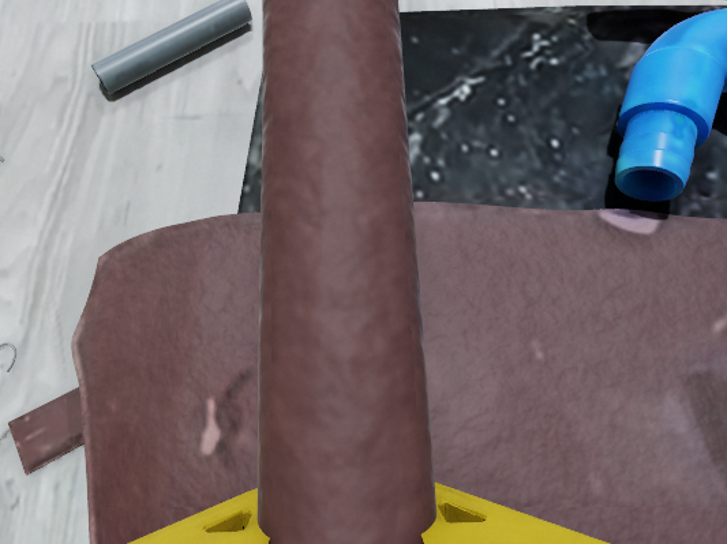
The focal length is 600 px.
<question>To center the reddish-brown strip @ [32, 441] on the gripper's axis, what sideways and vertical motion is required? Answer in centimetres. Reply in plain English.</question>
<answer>The sideways and vertical offset from the gripper's axis to the reddish-brown strip @ [32, 441] is 21 cm left and 20 cm down.</answer>
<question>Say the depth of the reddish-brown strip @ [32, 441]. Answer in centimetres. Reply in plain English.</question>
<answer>In camera coordinates, the reddish-brown strip has a depth of 40 cm.</answer>
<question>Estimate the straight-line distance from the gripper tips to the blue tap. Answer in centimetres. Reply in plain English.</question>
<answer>Measured at the fingertips, my distance to the blue tap is 14 cm.</answer>
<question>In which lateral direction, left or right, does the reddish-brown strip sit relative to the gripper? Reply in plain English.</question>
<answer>For alignment with the reddish-brown strip, the direction of travel is left.</answer>
